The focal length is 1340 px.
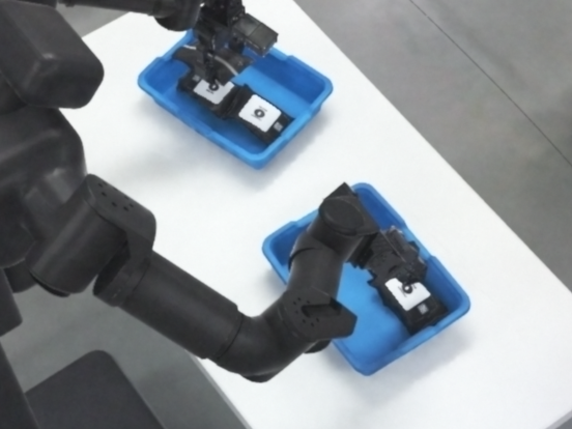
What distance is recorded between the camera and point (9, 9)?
1.656 m

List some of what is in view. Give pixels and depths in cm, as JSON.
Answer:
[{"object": "black packet", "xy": [227, 69], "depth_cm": 249.0}]

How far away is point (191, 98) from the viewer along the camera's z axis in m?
2.625

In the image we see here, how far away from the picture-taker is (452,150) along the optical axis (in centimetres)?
346.7

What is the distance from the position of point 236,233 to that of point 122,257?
0.809 m

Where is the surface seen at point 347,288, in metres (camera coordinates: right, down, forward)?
(0.109, 0.131, 2.383)

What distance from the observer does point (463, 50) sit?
3645mm

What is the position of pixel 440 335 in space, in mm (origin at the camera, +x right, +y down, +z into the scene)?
(268, 209, 2330)

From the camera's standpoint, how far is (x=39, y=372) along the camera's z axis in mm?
3169

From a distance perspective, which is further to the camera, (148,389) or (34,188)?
(148,389)

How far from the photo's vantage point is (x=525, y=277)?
2385 millimetres

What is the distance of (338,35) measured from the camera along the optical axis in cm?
369.1

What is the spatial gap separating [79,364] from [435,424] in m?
0.949

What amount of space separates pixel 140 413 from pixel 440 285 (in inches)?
31.96

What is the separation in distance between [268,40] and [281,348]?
75.1 cm

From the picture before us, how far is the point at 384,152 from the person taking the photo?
2541 mm

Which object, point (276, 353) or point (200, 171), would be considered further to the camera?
point (200, 171)

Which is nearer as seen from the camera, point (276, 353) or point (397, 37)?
point (276, 353)
